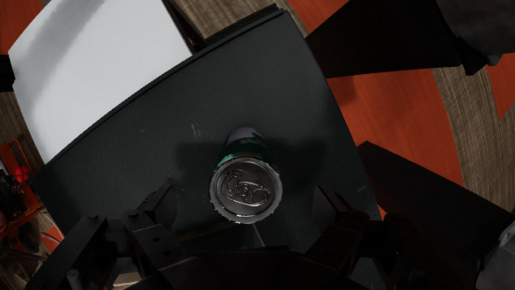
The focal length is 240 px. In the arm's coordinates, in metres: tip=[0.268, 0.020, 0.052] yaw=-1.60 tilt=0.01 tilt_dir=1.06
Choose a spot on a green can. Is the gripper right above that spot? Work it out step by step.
Green can: pixel (245, 174)
Going straight down, the gripper lands at: (245, 186)
Offset right in the image ≈ 0.001 m
Offset up in the image ≈ 0.009 m
Image right, in the arm's axes = (cos(yaw), sin(yaw)) = (cos(-1.60), sin(-1.60)) = (-0.029, -1.000)
Image up, in the arm's axes = (-sin(yaw), cos(yaw)) = (1.000, -0.029)
Move = offset right · image right + offset up · image up = 0.001 · (-0.029, -1.000) + 0.009 · (1.000, -0.029) = (0.009, -0.001) m
Target = tip + move = (0.268, 0.020) + (0.009, -0.001) = (0.277, 0.019) m
Length of the move = √(0.009² + (-0.001)²) = 0.009 m
Lined up (within 0.02 m)? 0.009 < 0.02, so yes
